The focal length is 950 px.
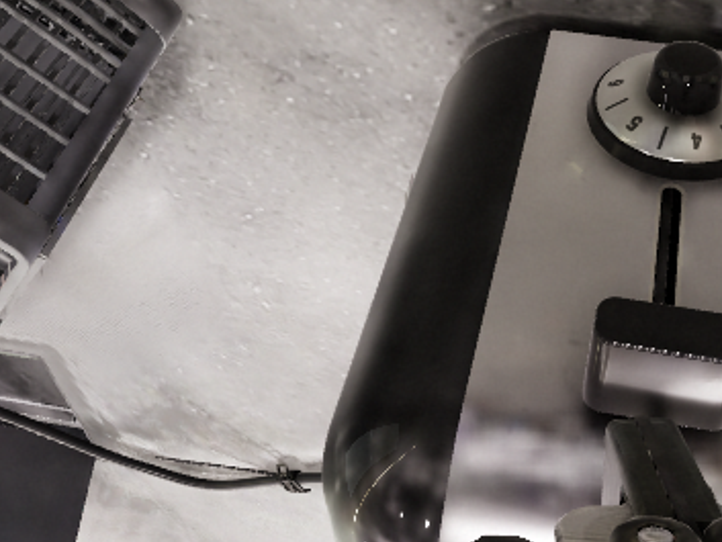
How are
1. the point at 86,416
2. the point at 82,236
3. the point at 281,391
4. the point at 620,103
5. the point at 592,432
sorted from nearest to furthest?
1. the point at 592,432
2. the point at 620,103
3. the point at 82,236
4. the point at 281,391
5. the point at 86,416

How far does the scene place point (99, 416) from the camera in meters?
0.622

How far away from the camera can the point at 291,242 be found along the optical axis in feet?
1.426

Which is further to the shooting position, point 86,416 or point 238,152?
point 86,416

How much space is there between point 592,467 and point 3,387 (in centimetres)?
53.1

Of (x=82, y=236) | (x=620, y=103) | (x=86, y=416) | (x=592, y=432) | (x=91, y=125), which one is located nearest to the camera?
(x=592, y=432)

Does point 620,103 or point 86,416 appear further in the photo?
point 86,416

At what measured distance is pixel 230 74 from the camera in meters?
0.366

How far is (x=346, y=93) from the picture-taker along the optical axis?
35.6 cm

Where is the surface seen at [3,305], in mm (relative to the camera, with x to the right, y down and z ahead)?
(-104, 10, 295)

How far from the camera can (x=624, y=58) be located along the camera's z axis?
0.280 meters

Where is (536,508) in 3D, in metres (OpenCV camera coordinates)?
(0.037, 0.050, 0.197)

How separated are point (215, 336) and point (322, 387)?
0.207ft

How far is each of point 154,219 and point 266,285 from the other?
0.197 ft

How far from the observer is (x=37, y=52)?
0.304 m

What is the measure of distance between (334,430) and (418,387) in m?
0.028

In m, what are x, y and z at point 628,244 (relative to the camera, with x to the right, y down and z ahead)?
(0.067, -0.007, 0.232)

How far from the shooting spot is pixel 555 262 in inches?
9.06

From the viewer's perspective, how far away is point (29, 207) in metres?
0.279

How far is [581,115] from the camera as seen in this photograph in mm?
265

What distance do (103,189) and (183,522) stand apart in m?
0.359

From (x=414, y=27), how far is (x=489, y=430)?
169mm

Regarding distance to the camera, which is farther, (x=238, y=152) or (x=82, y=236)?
(x=82, y=236)
